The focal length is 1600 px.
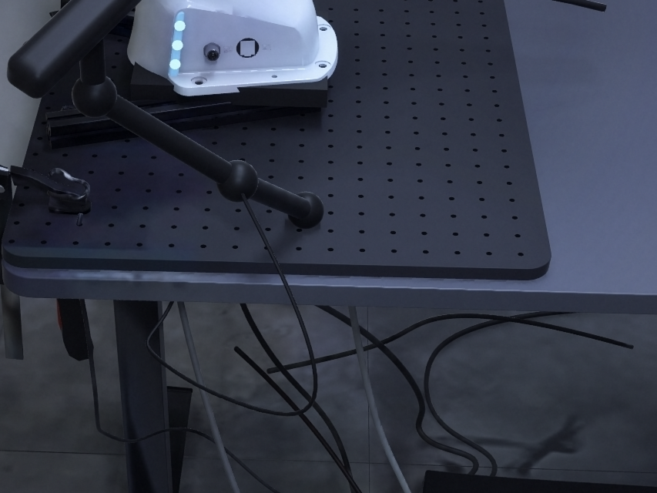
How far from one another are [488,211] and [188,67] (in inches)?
13.69

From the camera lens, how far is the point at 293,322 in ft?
8.50

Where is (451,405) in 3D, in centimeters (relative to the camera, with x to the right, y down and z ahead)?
(18.8, 24.2, 243.9)

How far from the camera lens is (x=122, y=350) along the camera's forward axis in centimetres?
194.2

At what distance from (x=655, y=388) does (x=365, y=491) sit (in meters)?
0.51

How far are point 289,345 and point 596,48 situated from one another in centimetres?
86.5

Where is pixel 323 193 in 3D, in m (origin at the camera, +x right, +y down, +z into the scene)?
(-0.005, -0.052, 1.582)

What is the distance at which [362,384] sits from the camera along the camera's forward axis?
247.3cm

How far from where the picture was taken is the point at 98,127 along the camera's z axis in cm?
162.6

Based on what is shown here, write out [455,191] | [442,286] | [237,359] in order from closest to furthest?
[442,286], [455,191], [237,359]

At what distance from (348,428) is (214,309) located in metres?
0.35

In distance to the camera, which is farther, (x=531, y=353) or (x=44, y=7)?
(x=531, y=353)

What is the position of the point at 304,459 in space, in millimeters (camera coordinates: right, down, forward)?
(-35, 311, 2335)

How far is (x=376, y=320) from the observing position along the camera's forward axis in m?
2.60

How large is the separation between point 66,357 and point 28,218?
997mm

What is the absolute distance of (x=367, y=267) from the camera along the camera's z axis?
1492mm

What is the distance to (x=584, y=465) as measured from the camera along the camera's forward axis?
2342 millimetres

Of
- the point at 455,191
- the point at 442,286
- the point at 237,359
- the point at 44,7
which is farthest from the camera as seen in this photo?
the point at 237,359

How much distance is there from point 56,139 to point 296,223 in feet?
0.91

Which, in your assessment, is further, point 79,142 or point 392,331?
point 392,331

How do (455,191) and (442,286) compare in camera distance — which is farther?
(455,191)

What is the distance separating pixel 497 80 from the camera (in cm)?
177.1

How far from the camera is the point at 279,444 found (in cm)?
235.9
